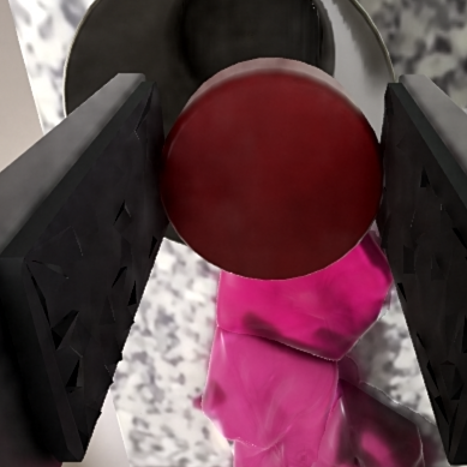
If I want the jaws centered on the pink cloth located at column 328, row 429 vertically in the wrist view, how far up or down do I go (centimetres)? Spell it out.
Down by twenty-five centimetres

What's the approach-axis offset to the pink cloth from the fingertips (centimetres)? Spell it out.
Twelve centimetres

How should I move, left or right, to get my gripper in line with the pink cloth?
Right

